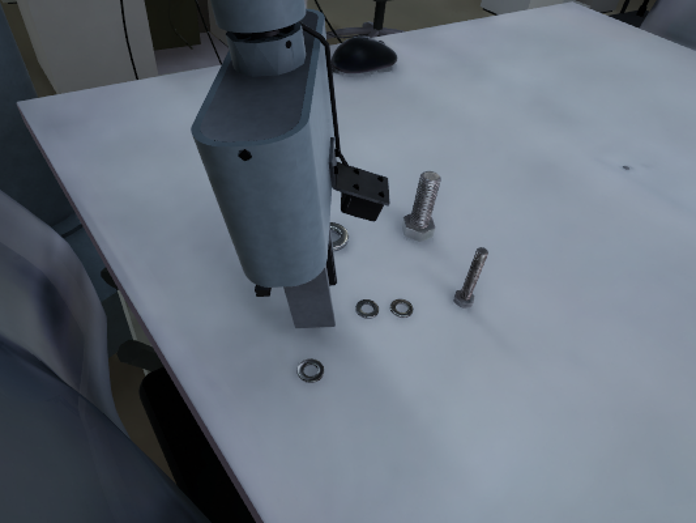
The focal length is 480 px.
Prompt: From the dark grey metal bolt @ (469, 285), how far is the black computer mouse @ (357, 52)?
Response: That's roughly 46.2 cm.

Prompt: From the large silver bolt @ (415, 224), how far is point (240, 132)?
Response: That's roughly 28.8 cm.

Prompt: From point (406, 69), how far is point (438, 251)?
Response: That's roughly 42.1 cm.

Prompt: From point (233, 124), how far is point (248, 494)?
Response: That's roughly 21.5 cm.

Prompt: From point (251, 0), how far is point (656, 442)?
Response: That's roughly 37.5 cm.

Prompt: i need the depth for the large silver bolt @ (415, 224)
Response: Approximately 45.8 cm.

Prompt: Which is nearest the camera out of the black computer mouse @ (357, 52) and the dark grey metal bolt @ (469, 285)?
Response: Looks like the dark grey metal bolt.

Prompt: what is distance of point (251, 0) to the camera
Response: The camera is 20.2 cm from point (251, 0).

